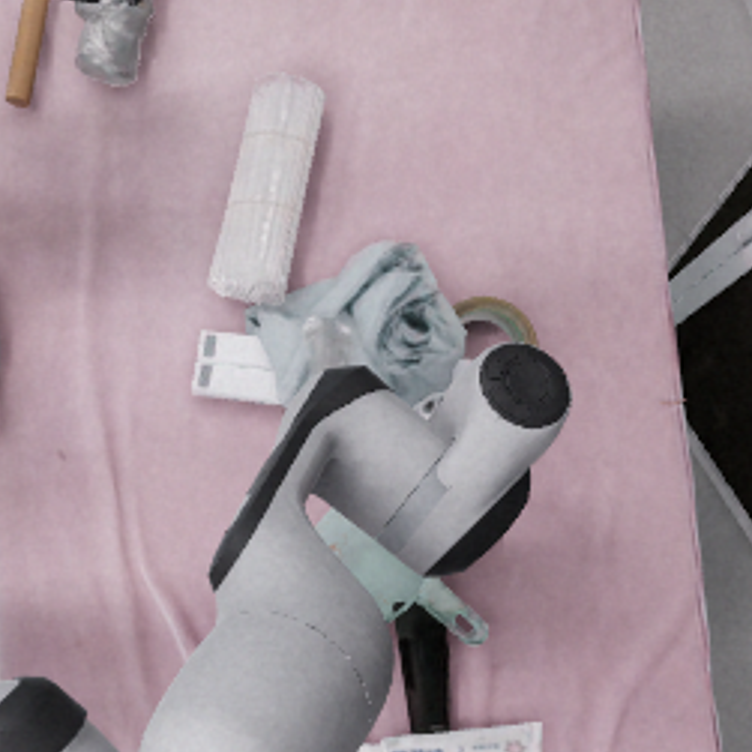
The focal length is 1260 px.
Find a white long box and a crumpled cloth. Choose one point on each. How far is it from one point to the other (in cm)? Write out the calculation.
White long box: pixel (247, 373), depth ≈ 126.9 cm
Crumpled cloth: pixel (402, 340), depth ≈ 123.0 cm
Difference in the image plane ≈ 15.5 cm
Depth difference = 126.9 - 123.0 = 3.9 cm
Distance = √(difference in the image plane² + depth difference²) = √(15.5² + 3.9²) = 16.0 cm
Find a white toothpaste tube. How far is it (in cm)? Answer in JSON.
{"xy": [516, 744], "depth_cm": 125.3}
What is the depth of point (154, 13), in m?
1.303
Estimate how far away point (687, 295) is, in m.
1.718
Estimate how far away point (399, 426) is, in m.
0.908
